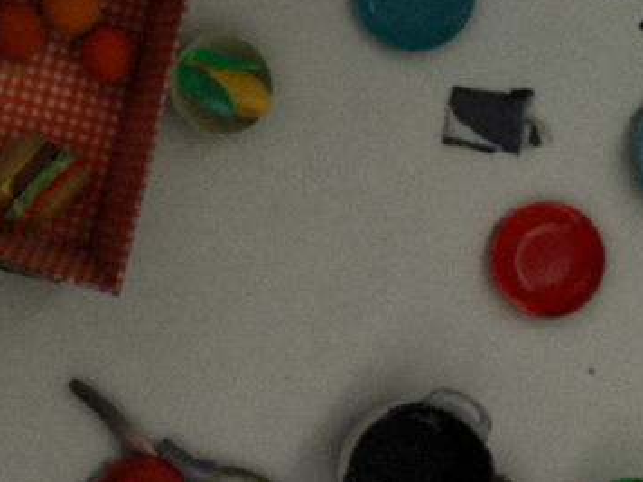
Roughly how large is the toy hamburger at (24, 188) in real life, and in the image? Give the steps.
Real size ≈ 6.8 cm
Edges: (1, 212), (64, 149)
Apparent size = √((64 − 1)² + (212 − 149)²) = 89 px
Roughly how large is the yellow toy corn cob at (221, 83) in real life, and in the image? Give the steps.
Real size ≈ 8.2 cm
Edges: (177, 67), (272, 103)
Apparent size = √((272 − 177)² + (103 − 67)²) = 102 px
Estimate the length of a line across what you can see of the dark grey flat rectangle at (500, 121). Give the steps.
Real size ≈ 8.3 cm
Edges: (444, 120), (545, 123)
Apparent size = √((545 − 444)² + (123 − 120)²) = 101 px
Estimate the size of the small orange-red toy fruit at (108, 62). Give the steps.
Real size ≈ 4.5 cm
Edges: (108, 25), (108, 83)
Apparent size = 83 − 25 = 58 px
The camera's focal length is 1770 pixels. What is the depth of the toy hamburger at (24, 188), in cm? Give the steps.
Distance from the camera = focal length × real size / apparent size = 1770 × 6.8 / 89 = 135.2 cm
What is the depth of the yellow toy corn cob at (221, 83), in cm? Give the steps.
Distance from the camera = focal length × real size / apparent size = 1770 × 8.2 / 102 = 142.3 cm
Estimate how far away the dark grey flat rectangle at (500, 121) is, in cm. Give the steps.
Distance from the camera = focal length × real size / apparent size = 1770 × 8.3 / 101 = 145.5 cm
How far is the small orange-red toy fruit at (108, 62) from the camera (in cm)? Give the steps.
Distance from the camera = focal length × real size / apparent size = 1770 × 4.5 / 58 = 137.3 cm
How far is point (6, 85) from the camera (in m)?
1.421
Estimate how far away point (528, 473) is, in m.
1.452
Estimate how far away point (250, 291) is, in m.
1.437
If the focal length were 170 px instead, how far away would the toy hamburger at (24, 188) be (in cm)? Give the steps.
Distance from the camera = focal length × real size / apparent size = 170 × 6.8 / 89 = 13.0 cm
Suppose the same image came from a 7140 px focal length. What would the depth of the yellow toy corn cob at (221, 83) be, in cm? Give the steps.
Distance from the camera = focal length × real size / apparent size = 7140 × 8.2 / 102 = 574.0 cm
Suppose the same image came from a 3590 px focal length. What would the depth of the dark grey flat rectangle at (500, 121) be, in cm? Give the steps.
Distance from the camera = focal length × real size / apparent size = 3590 × 8.3 / 101 = 295.0 cm
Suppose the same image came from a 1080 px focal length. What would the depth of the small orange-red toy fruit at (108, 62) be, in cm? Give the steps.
Distance from the camera = focal length × real size / apparent size = 1080 × 4.5 / 58 = 83.8 cm
